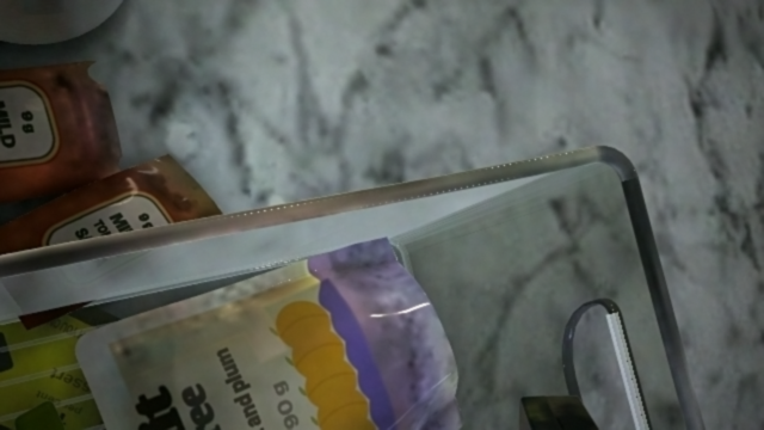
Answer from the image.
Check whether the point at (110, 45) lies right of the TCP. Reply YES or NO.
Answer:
NO.
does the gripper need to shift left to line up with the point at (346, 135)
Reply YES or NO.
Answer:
YES.
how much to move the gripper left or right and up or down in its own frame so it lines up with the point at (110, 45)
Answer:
12.0 cm to the left, then 8.0 cm up.
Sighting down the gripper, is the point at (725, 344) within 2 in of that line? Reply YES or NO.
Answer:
NO.
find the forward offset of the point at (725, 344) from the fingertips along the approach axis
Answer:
17.2 cm.
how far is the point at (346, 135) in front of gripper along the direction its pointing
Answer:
14.2 cm.
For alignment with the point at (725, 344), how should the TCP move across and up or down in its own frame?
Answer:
10.7 cm to the right, then 3.7 cm down.
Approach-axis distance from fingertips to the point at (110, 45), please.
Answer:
12.2 cm.
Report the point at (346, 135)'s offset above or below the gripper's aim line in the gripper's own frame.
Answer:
5.0 cm up.
